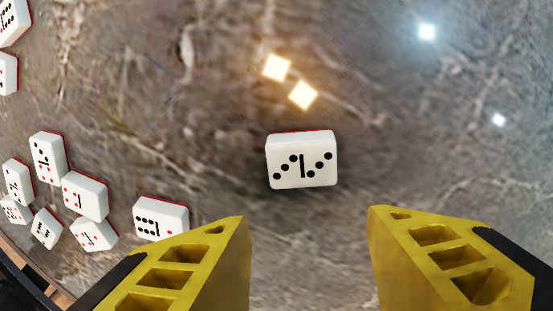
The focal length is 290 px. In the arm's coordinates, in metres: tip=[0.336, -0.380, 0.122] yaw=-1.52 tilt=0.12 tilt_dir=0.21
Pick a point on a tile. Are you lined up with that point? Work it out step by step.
Tile: pixel (298, 155)
Spot straight below the gripper: (306, 178)
Error right in the image ≈ -0.002 m
Error up in the image ≈ 0.011 m
Image right, in the arm's axes = (cos(yaw), sin(yaw)) = (cos(-1.52), sin(-1.52)) = (0.051, -0.999)
Image up, in the arm's axes = (-sin(yaw), cos(yaw)) = (0.999, 0.051)
Move = error right × image right + error up × image up = -0.002 × (0.051, -0.999) + 0.011 × (0.999, 0.051) = (0.011, 0.003) m
Target = tip + move = (0.336, -0.380) + (0.011, 0.003) = (0.347, -0.377) m
Distance to move = √(0.011² + 0.003²) = 0.011 m
Lined up (within 0.02 m)? 0.011 < 0.02, so yes
